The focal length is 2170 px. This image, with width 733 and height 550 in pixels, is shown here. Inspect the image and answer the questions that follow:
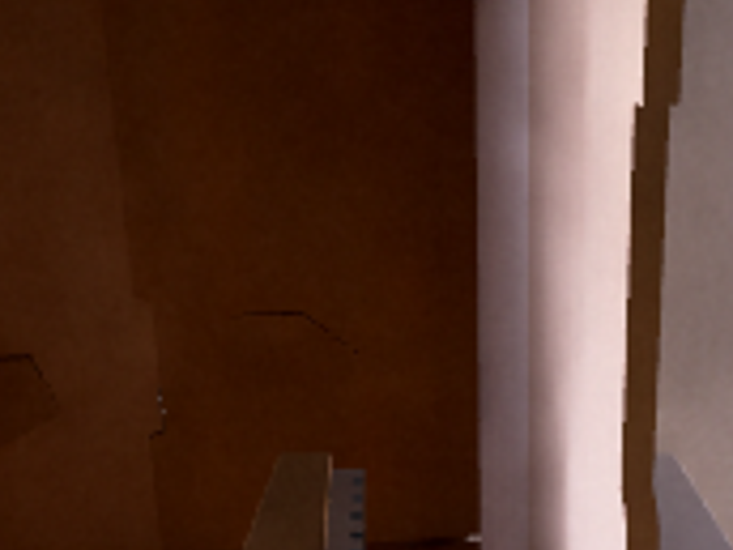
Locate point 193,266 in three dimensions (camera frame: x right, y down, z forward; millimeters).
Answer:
(-25, -1, 316)

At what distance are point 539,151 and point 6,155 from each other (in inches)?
6.62

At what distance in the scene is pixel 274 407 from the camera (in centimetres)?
32.9

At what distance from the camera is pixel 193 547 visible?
342mm

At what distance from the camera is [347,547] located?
0.176 metres

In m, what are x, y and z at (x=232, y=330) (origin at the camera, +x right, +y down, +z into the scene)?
(-0.020, 0.008, 0.322)

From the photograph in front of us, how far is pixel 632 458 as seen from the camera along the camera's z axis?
11.7cm

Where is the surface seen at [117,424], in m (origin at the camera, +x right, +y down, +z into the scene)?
(-0.038, 0.023, 0.331)

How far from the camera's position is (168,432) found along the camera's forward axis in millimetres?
331

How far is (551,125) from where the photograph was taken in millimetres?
144

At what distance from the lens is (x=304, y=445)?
33.3cm

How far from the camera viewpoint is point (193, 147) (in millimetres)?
307

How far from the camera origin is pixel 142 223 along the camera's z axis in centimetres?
31.2
